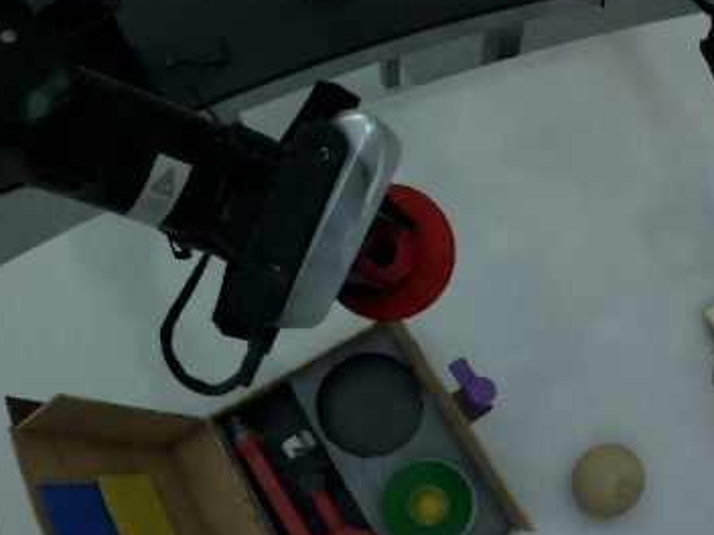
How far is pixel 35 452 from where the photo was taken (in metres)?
0.286

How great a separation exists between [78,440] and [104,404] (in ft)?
0.159

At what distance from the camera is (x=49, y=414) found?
0.290 metres

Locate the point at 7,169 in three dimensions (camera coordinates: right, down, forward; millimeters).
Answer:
(-143, -42, 186)

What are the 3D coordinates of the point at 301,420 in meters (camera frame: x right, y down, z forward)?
(-0.050, 0.137, 0.467)

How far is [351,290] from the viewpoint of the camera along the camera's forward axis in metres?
0.307

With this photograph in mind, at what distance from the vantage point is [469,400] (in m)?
0.369

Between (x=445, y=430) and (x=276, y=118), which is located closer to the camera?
(x=445, y=430)

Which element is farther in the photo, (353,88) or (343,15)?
(353,88)

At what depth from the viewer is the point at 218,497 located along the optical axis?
0.414m

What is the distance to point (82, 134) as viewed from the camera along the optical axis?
0.613 feet

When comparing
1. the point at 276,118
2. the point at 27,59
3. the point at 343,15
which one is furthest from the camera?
the point at 276,118

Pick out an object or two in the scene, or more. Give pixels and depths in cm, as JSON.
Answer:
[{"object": "round beige ball", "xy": [599, 487], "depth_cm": 38.8}, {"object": "lamp shade", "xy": [396, 519], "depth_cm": 39.1}, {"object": "lamp stem", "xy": [248, 444], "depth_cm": 43.0}]

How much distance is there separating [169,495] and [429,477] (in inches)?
8.36

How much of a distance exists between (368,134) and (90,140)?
108mm

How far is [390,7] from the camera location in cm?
60.7

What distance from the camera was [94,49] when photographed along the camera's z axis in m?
0.483

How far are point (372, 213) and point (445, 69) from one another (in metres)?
1.593
